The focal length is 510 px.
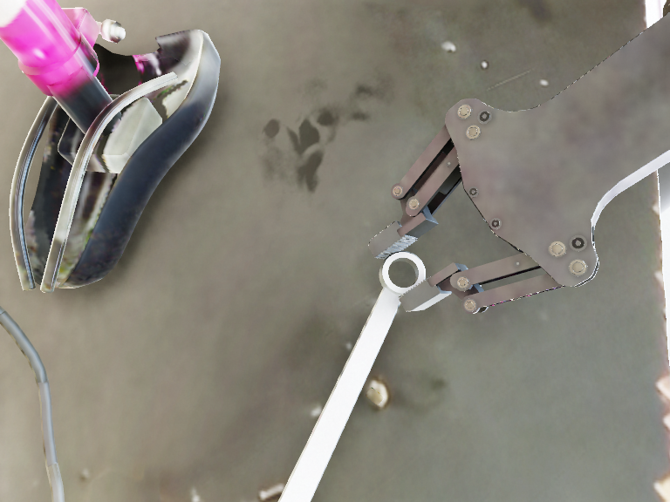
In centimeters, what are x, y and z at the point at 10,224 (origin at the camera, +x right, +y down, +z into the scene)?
(-16.0, -1.3, 25.2)

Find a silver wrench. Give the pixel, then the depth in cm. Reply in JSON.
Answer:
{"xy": [326, 444], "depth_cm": 20.5}

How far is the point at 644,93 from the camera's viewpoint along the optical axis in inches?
7.28

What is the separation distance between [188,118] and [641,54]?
0.223 meters

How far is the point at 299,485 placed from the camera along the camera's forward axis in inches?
7.77

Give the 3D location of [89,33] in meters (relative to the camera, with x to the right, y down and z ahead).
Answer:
(-0.125, -0.111, 0.259)

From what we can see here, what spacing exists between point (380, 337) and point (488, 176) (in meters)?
0.084

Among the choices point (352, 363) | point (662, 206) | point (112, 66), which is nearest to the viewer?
point (352, 363)

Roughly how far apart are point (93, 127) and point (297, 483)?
19.7 centimetres

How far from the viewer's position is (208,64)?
11.56 inches

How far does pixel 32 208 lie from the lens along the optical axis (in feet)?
0.901

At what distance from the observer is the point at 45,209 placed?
0.919 feet

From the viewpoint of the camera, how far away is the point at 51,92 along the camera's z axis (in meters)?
0.251

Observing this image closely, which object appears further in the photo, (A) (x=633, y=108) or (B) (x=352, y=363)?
(B) (x=352, y=363)

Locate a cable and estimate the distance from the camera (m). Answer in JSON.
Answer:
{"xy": [45, 388], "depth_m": 0.221}

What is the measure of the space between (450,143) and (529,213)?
0.167 feet

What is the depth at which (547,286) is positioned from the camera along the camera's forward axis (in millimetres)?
199

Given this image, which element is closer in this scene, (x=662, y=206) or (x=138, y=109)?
(x=138, y=109)

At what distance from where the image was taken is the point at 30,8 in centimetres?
22.0
